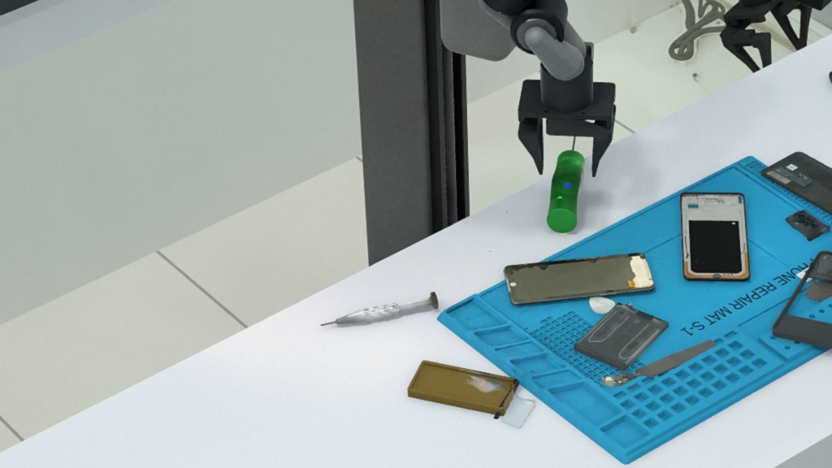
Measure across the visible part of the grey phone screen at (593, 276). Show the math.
Physical size ≈ 15.6 cm
Edge pixels: (507, 285), (649, 271)
Size in pixels = √((649 - 507)² + (285 - 271)²) = 143 px
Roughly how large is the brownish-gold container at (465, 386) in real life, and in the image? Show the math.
Physical size ≈ 10.7 cm
Edge pixels: (414, 375), (511, 400)
Size in pixels = √((511 - 414)² + (400 - 375)²) = 100 px
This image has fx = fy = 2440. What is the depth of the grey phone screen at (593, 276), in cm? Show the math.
Distance = focal length · physical size / size in pixels = 2440 · 15.6 / 143 = 266.2 cm
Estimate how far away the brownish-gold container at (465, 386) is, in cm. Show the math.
Distance = focal length · physical size / size in pixels = 2440 · 10.7 / 100 = 261.1 cm
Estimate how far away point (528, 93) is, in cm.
266.3
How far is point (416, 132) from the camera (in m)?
3.16
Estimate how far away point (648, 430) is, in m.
2.43
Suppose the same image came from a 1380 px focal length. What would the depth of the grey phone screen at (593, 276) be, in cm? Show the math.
Distance = focal length · physical size / size in pixels = 1380 · 15.6 / 143 = 150.5 cm
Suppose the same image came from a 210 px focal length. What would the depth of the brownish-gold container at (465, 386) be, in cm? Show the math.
Distance = focal length · physical size / size in pixels = 210 · 10.7 / 100 = 22.5 cm
